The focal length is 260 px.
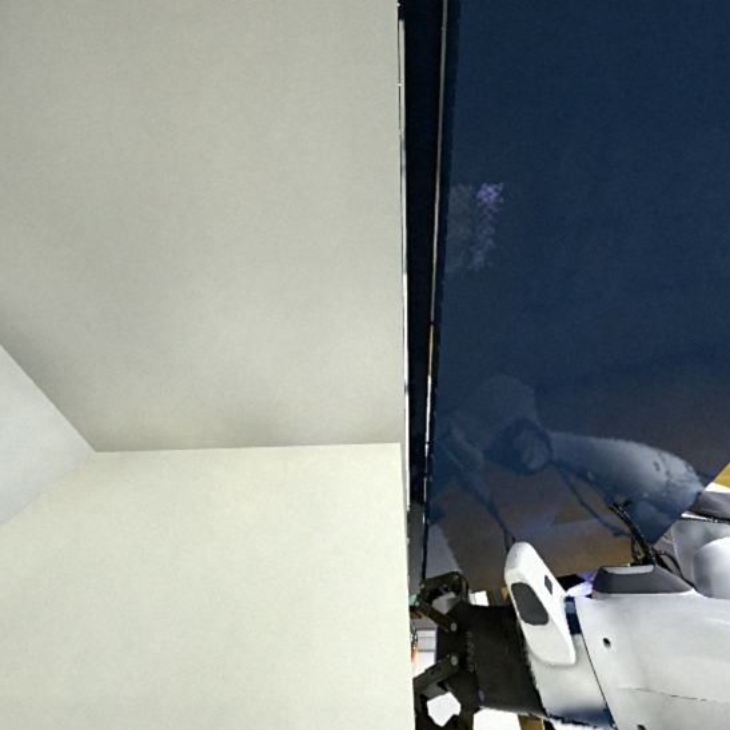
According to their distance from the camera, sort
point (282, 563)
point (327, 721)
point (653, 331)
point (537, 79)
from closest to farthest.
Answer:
point (327, 721) → point (537, 79) → point (282, 563) → point (653, 331)

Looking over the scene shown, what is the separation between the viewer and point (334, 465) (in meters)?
0.25

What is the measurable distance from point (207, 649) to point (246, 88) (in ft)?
0.99

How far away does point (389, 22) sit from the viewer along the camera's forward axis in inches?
5.26

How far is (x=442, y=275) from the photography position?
18.6cm

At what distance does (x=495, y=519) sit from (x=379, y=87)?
444 mm

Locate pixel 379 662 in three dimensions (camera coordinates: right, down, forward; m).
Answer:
(0.011, 0.157, 0.129)

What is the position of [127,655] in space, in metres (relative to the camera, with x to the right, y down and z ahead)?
(-0.127, 0.163, 0.149)

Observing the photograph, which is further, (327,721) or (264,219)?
(264,219)

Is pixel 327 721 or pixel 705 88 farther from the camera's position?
pixel 705 88

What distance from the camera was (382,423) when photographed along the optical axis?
0.25 m

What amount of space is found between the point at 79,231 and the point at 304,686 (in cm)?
30.1

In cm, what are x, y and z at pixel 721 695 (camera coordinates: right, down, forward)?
(22.8, 21.2, 13.4)

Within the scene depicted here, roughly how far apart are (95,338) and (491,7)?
33.2 cm

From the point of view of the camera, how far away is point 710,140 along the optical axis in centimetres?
15.1

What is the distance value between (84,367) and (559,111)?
393 millimetres

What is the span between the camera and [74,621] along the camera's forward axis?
168 mm

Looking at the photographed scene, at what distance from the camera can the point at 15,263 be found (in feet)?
0.70

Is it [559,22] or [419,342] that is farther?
[419,342]

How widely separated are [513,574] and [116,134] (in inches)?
16.90

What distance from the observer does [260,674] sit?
0.13m

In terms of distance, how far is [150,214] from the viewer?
0.19 m

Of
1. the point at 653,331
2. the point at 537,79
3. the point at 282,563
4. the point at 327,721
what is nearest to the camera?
the point at 327,721
